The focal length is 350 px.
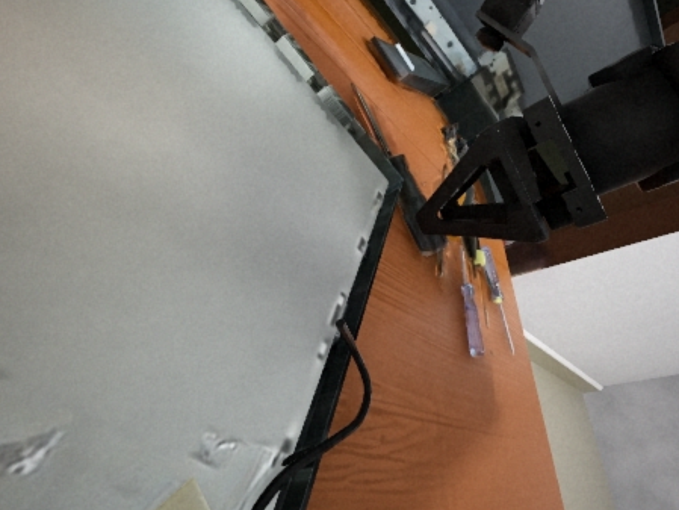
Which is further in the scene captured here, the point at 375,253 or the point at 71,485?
the point at 375,253

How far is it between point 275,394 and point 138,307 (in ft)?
0.151

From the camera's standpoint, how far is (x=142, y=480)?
0.088m

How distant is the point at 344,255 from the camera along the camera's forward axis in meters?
0.158

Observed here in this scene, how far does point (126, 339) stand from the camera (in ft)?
0.308

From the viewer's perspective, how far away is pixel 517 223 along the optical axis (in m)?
0.173

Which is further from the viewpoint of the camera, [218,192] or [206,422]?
[218,192]

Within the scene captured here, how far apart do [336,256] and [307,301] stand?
2.7 cm

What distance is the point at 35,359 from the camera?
0.271ft

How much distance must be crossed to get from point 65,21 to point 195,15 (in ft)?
0.166

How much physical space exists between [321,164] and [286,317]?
0.078 m

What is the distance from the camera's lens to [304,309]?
133mm

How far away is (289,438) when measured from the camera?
11.4 centimetres

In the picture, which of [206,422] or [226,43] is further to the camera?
[226,43]

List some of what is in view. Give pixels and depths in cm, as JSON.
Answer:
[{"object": "black cable", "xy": [300, 460], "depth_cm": 10.9}, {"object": "small purple screwdriver", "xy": [495, 283], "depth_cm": 31.7}, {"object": "purple clear handled screwdriver", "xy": [466, 288], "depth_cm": 27.0}]

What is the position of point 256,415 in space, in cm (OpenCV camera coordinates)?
(-2.2, 4.5, 10.9)

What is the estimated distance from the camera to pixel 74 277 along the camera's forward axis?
9.1 cm

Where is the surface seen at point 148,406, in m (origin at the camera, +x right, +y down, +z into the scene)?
(-0.043, 0.034, 0.093)
